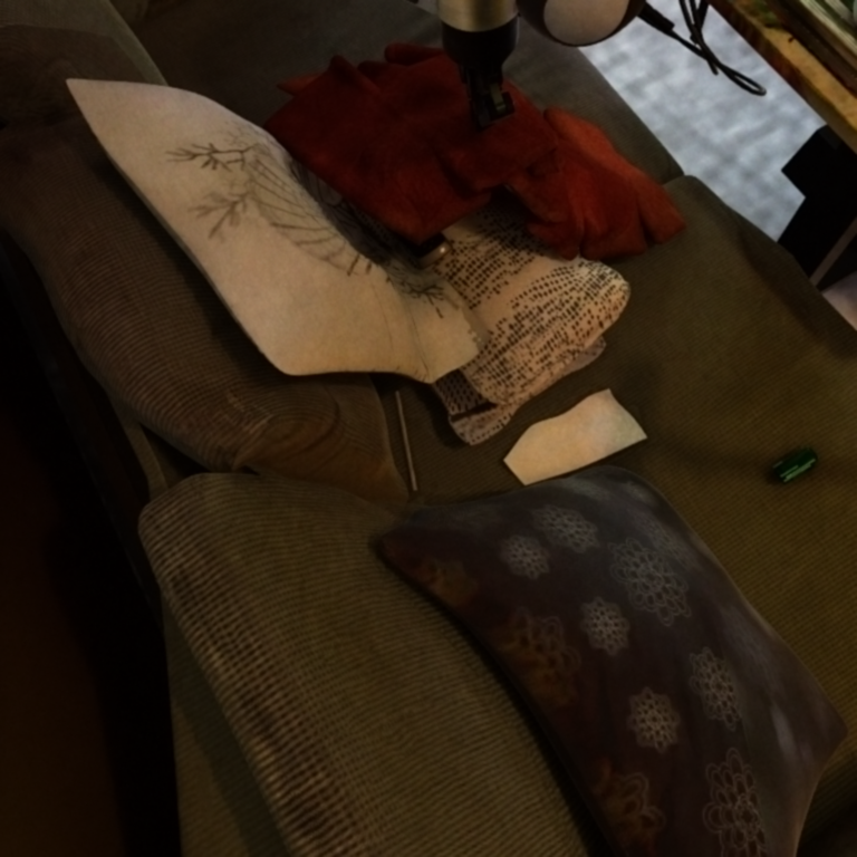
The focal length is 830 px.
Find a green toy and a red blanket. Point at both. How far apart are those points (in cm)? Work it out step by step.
Green toy: pixel (790, 469), depth ~ 107.7 cm
Red blanket: pixel (567, 181), depth ~ 106.8 cm
Offset across the image ~ 47.1 cm
Depth offset = 107.7 - 106.8 = 0.9 cm
Straight-line distance = sqrt(offset across the image**2 + depth offset**2) = sqrt(47.1**2 + 0.9**2) = 47.1 cm
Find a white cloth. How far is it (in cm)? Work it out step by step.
Position in the image: (567, 433)
Edges: (509, 467), (628, 412)
Size in the image = sqrt((628 - 509)**2 + (467 - 412)**2) = 131 px
Physical size ~ 18.4 cm
Depth = focal length * physical size / size in the image = 830 * 18.4 / 131 = 116.6 cm
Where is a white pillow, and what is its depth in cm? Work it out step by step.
Position in the image: (295, 295)
Edges: (66, 80), (432, 382)
Size in the image = sqrt((432 - 66)**2 + (382 - 80)**2) = 475 px
Physical size ~ 49.8 cm
Depth = focal length * physical size / size in the image = 830 * 49.8 / 475 = 87.0 cm
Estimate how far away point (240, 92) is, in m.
1.42
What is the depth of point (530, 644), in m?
0.76
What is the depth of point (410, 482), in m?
1.16
